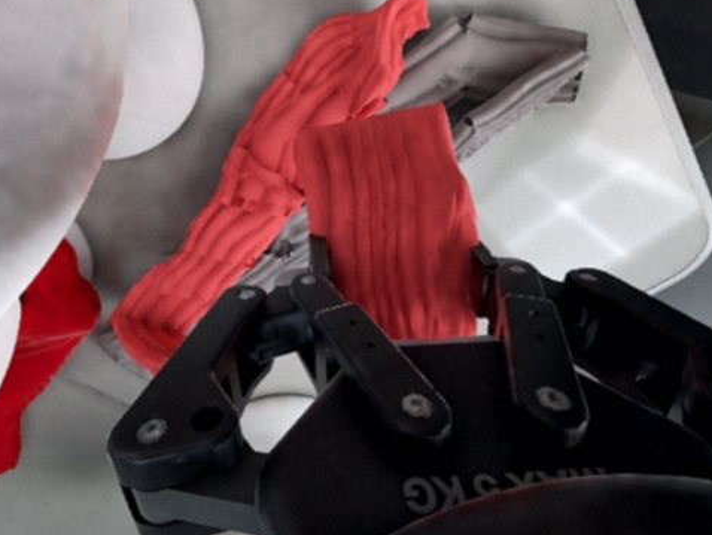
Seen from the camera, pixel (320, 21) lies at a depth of 247 millimeters.
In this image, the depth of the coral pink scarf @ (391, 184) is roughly 151 millimeters.
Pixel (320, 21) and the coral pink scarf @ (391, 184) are 165 millimeters apart.
